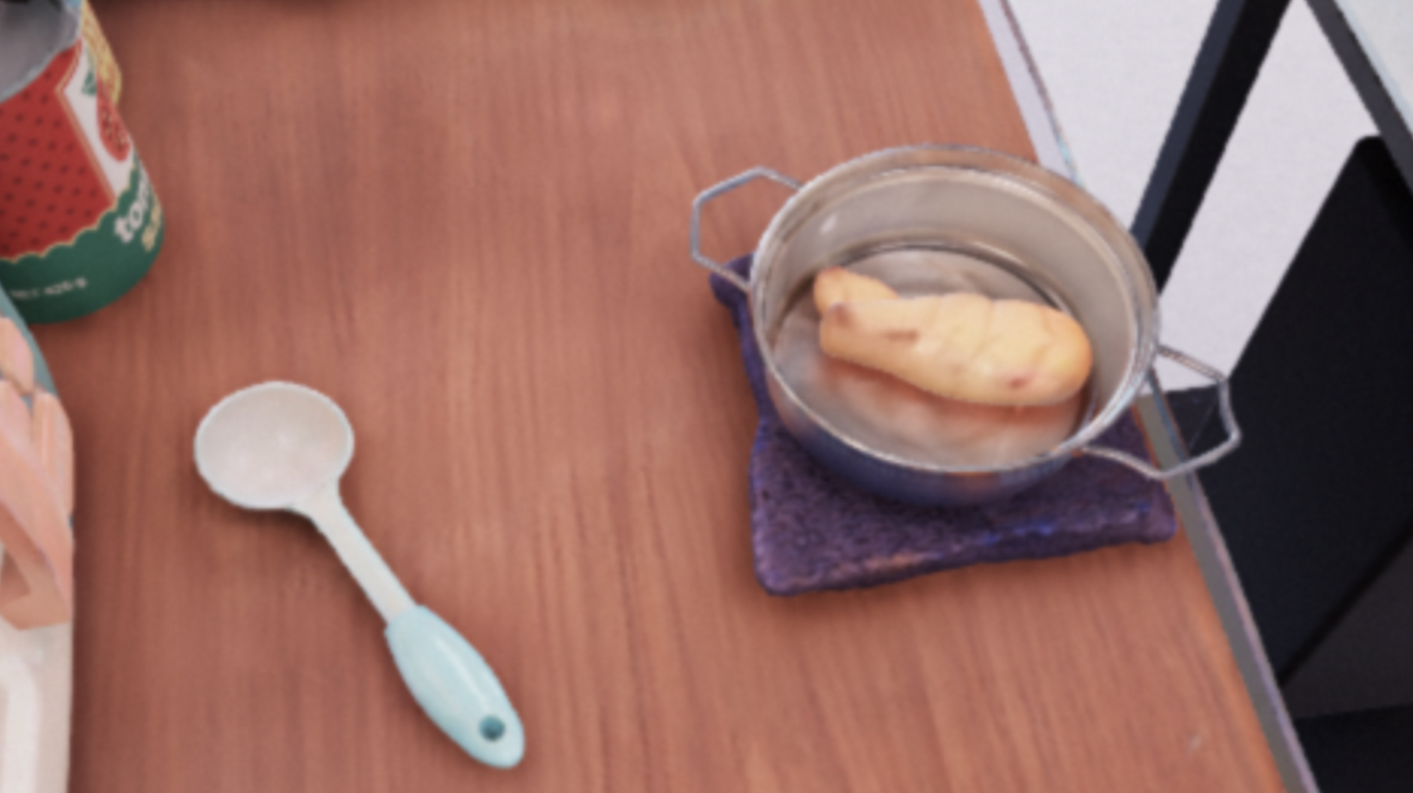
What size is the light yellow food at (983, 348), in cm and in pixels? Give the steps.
Actual size ≈ 6.7 cm
Edge pixels: (823, 319), (1088, 368)
Size in pixels = √((1088 - 823)² + (368 - 319)²) = 269 px
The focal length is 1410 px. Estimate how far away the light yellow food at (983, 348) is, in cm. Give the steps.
Distance from the camera = focal length · actual size / size in pixels = 1410 · 6.7 / 269 = 35.1 cm
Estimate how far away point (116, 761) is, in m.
0.36
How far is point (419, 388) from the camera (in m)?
0.41
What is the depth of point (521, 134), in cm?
45.2
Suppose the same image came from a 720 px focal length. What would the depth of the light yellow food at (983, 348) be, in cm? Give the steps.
Distance from the camera = focal length · actual size / size in pixels = 720 · 6.7 / 269 = 17.9 cm
